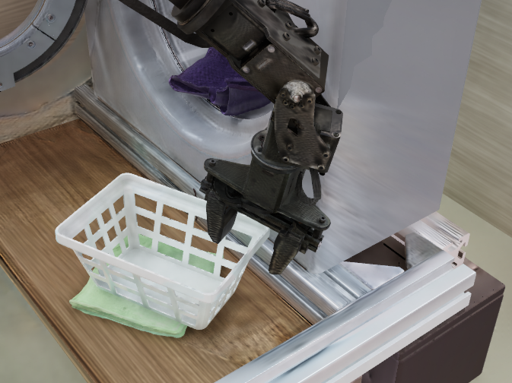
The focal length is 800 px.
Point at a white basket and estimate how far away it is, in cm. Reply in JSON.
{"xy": [145, 273], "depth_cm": 60.7}
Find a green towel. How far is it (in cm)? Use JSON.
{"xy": [153, 321], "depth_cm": 65.7}
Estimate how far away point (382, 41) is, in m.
0.565
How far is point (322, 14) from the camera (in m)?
0.534
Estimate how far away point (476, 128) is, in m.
0.968
